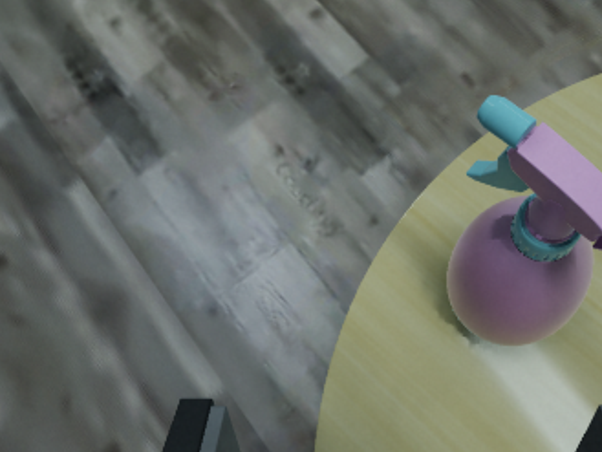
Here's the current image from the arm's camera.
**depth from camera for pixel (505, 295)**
25.0 centimeters

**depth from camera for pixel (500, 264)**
24.1 centimeters

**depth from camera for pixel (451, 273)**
30.5 centimeters

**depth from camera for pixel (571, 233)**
20.6 centimeters

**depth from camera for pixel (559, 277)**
23.1 centimeters

